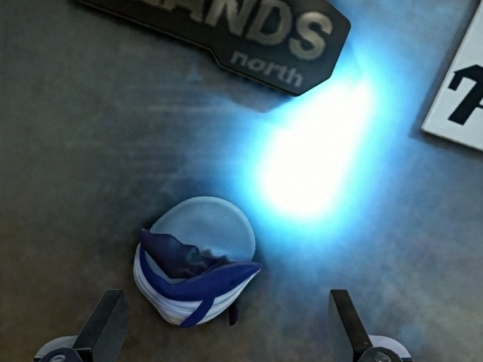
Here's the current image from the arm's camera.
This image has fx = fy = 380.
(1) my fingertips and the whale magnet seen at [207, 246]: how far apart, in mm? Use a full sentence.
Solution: Measured from the fingertips, the whale magnet seen at [207, 246] is 34 millimeters away.
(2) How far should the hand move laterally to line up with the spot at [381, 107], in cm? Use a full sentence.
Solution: Relative to the jaws, the side-to-side position of the spot at [381, 107] is 8.3 centimeters to the right.
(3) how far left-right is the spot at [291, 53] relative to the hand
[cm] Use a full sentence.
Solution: For the fingers to line up with the spot at [291, 53], the hand should shift 3.2 centimeters to the right.
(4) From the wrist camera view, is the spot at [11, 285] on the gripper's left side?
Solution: yes
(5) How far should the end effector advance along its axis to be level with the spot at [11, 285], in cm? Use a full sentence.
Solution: Along the tool axis, the spot at [11, 285] sits beyond the tool tip by 3.3 centimeters.
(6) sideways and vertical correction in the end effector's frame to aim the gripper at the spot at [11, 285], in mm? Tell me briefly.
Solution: You'd move 120 millimeters to the left and 17 millimeters down.
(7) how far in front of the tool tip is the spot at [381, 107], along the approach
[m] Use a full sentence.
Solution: The forward distance from the fingertips along the gripper's axis to the spot at [381, 107] is 0.059 meters.
